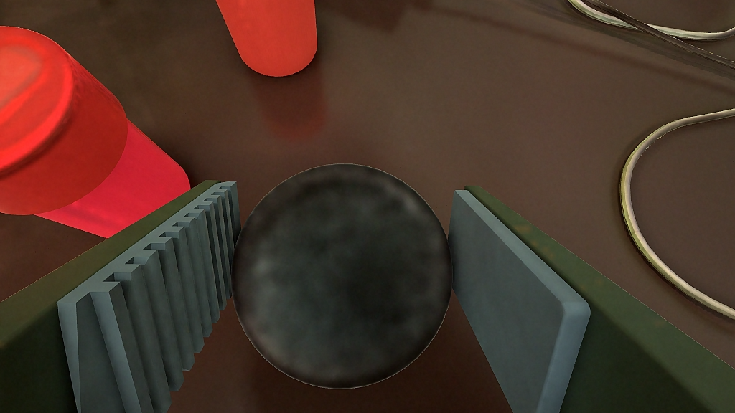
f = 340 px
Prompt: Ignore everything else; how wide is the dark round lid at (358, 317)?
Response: That'd be about 5.1 centimetres.

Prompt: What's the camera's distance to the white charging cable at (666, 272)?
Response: 16.6 centimetres.

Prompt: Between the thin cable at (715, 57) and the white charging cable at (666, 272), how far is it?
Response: That's roughly 14.4 centimetres.

